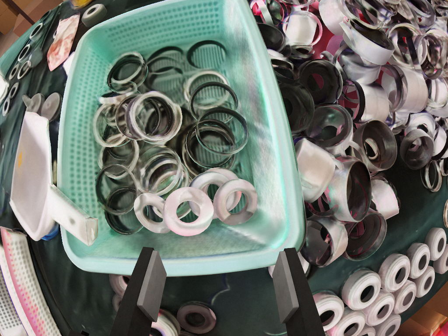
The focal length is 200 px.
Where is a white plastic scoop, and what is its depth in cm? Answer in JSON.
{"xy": [35, 170], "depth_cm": 26.0}
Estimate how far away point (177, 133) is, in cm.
26.9
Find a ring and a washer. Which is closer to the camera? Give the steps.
Ring: at (116, 138), depth ≈ 25.4 cm
Washer: at (220, 213), depth ≈ 22.8 cm
Depths: 22.8 < 25.4
Answer: washer
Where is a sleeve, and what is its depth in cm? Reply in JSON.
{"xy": [398, 263], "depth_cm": 20.4}
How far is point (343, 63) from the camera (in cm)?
21.4
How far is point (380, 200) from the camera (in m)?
0.194
